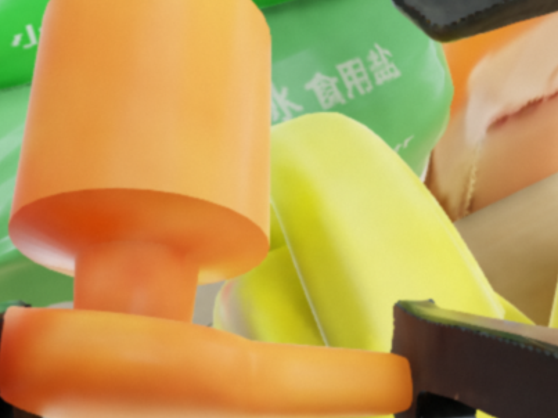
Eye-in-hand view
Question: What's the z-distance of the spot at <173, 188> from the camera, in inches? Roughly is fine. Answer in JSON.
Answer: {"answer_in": 3}

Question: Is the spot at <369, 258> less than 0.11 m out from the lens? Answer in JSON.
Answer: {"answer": false}

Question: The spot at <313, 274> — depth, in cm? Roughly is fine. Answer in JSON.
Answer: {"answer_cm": 17}

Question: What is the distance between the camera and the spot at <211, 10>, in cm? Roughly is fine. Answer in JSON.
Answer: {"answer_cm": 9}

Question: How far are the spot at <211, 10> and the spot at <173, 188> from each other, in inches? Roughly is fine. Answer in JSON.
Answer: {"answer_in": 1}

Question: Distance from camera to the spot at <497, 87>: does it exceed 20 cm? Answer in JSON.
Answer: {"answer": true}

